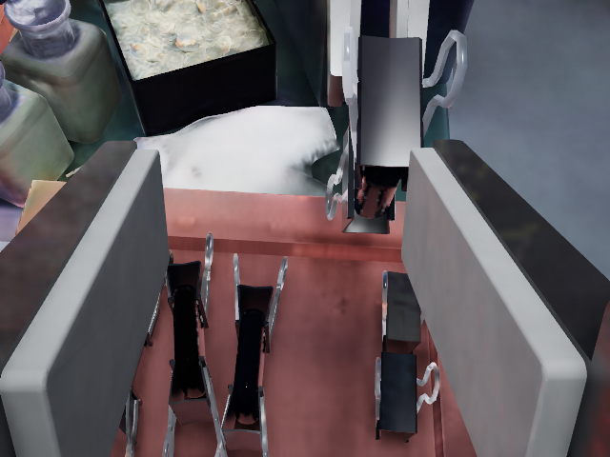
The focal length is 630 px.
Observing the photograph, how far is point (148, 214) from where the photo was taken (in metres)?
0.077

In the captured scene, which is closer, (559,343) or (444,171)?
(559,343)

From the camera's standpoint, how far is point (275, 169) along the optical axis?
0.412 m

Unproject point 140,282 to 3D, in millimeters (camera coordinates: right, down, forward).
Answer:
(-19, 6, 72)

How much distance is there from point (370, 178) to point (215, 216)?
6.32 inches

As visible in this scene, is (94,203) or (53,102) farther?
(53,102)

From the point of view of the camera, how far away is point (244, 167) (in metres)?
0.415

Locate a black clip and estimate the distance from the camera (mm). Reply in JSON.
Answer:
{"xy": [181, 275], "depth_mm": 273}

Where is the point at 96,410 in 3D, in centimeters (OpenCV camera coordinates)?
(-1.8, 1.6, 5.4)

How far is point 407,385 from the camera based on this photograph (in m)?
0.256

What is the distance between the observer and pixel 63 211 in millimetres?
64

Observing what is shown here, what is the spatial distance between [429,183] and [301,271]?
0.747ft

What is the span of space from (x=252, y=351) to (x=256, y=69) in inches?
9.67

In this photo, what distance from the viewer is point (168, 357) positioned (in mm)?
278

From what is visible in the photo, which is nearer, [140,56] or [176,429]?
[176,429]

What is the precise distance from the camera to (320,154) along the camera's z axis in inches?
17.30

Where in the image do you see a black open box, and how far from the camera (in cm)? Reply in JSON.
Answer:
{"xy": [159, 110], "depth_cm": 42.8}

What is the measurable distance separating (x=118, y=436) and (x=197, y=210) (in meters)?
0.108

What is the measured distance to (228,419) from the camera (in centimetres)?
24.0
